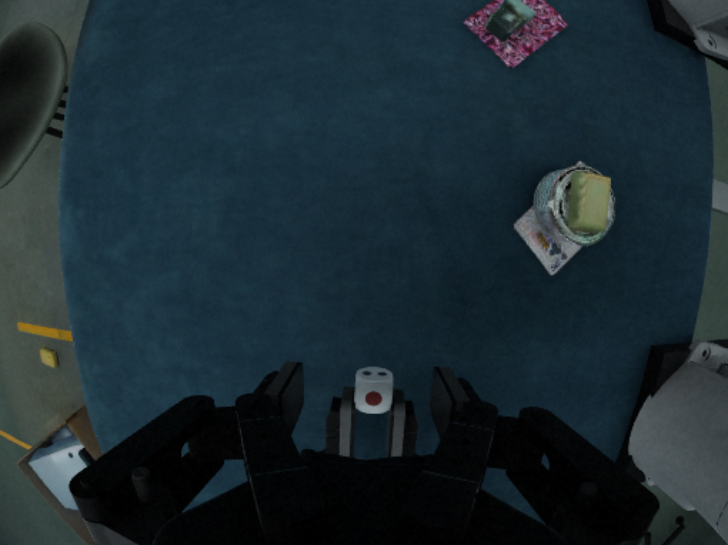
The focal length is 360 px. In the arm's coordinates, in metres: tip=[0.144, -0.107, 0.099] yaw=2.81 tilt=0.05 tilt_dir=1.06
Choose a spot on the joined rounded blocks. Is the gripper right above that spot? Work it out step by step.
Joined rounded blocks: at (506, 13)
Going straight down, the gripper lands at: (367, 382)
Gap right in the image ~ 0.092 m
Gap up in the image ~ 0.244 m
Image right, in the arm's axes = (cos(yaw), sin(yaw)) = (cos(2.81), sin(2.81)) = (-0.946, 0.326)
Image up, in the arm's axes = (-sin(yaw), cos(yaw)) = (-0.326, -0.946)
Move = gap right * image right + gap up * image up = 0.092 * (-0.946, 0.326) + 0.244 * (-0.326, -0.946) = (-0.167, -0.201) m
New position = tip + move = (0.144, -0.107) + (-0.167, -0.201) = (-0.023, -0.308) m
Distance to move = sqrt((-0.167)**2 + (-0.201)**2) = 0.261 m
Lined up (within 0.02 m)? 0.261 >= 0.02, so no
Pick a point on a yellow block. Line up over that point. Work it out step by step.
Yellow block: at (593, 186)
Going straight down, the gripper lands at: (367, 382)
Gap right in the image ~ 0.146 m
Gap up in the image ~ 0.106 m
Image right, in the arm's axes = (cos(yaw), sin(yaw)) = (cos(2.81), sin(2.81)) = (-0.946, 0.326)
Image up, in the arm's axes = (-sin(yaw), cos(yaw)) = (-0.326, -0.946)
Move = gap right * image right + gap up * image up = 0.146 * (-0.946, 0.326) + 0.106 * (-0.326, -0.946) = (-0.173, -0.053) m
New position = tip + move = (0.144, -0.107) + (-0.173, -0.053) = (-0.029, -0.160) m
Distance to move = sqrt((-0.173)**2 + (-0.053)**2) = 0.181 m
Lined up already (within 0.02 m)? 0.181 >= 0.02, so no
